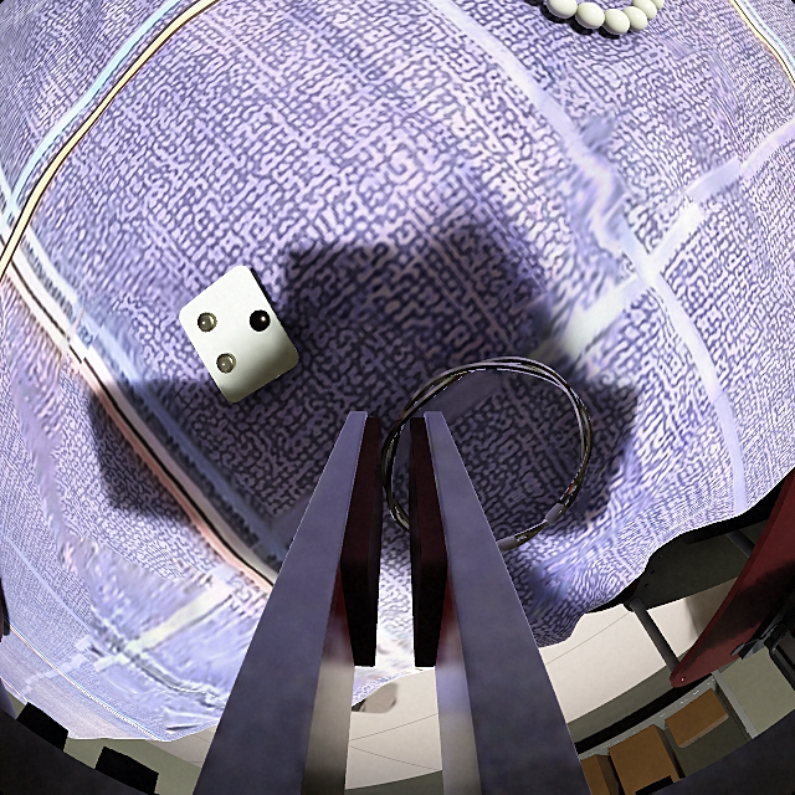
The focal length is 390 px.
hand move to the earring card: Left by 41 millimeters, up by 26 millimeters, forward by 20 millimeters
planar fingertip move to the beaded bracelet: Right by 59 millimeters, up by 126 millimeters
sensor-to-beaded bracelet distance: 62 millimeters
